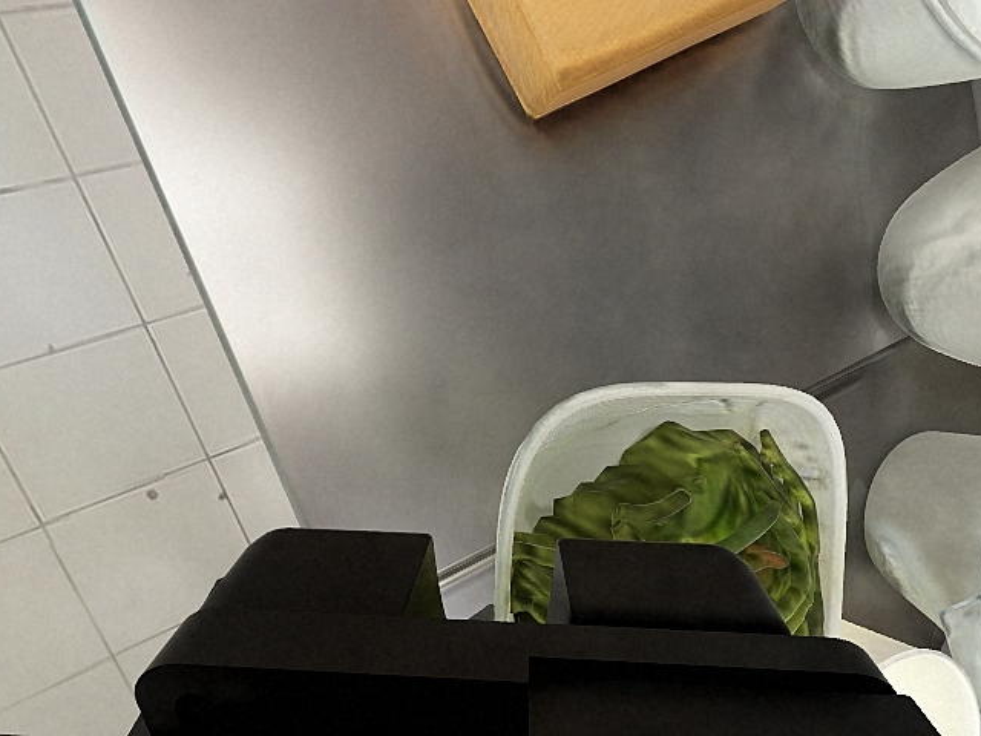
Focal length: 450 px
If the hand keeps moving straight where it points, how far until the fingertips are level with the green bean at 756,525?
Approx. 0.5 inches
If the hand keeps moving straight where it points, how far until the fingertips are level with the white tub at 955,532?
Approx. 5.0 inches
Lateral offset direction of the green bean at 756,525 relative to the TCP: left or right?
Right
Is the white tub at 955,532 on the gripper's right or left side?
Right
Camera frame question: should the TCP go up or down to point at the green bean at 756,525?
Up
